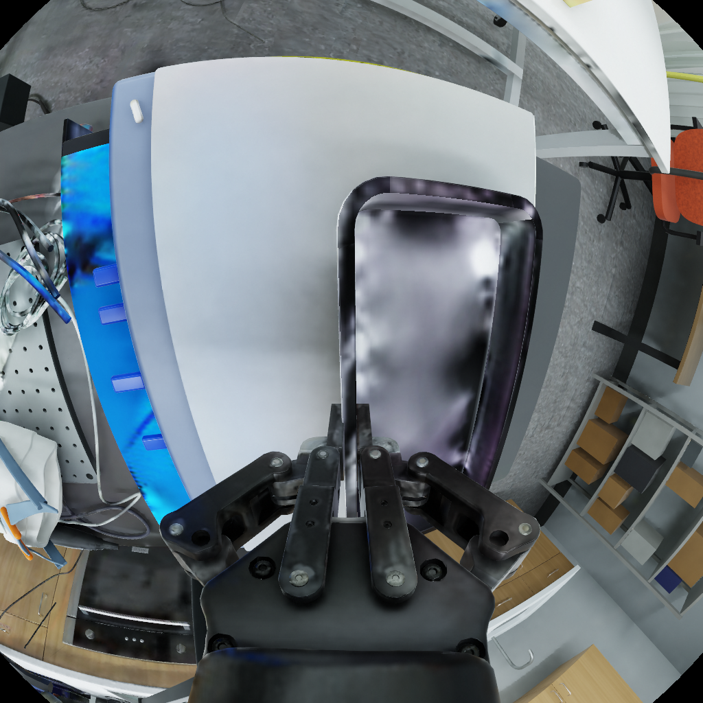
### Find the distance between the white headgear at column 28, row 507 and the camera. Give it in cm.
Around 15.3 cm.

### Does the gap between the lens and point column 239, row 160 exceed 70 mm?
Yes.

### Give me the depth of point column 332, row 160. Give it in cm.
Around 15.5 cm.

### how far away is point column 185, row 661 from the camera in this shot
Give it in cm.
Around 61.0 cm.

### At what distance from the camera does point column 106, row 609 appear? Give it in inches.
Around 25.6 in.

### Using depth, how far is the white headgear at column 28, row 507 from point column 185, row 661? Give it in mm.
Around 1067 mm.

